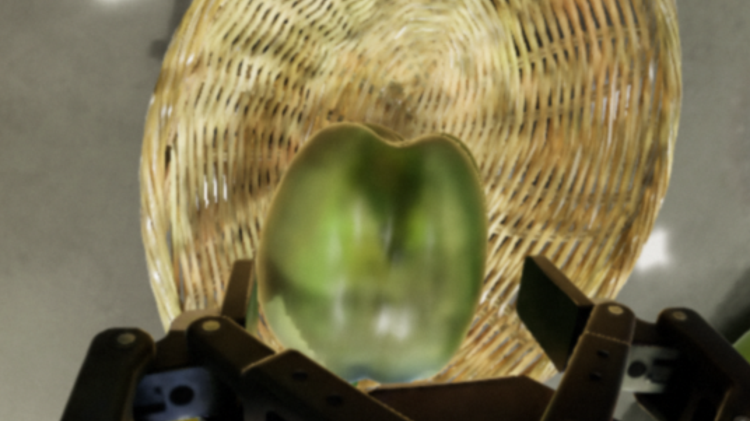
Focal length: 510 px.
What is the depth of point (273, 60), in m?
0.17
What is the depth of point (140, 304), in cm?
22.9
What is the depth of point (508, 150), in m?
0.20
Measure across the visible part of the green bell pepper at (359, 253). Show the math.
Physical size ≈ 7.1 cm
Edge pixels: (259, 240), (485, 271)
Size in pixels = √((485 - 259)² + (271 - 240)²) = 228 px
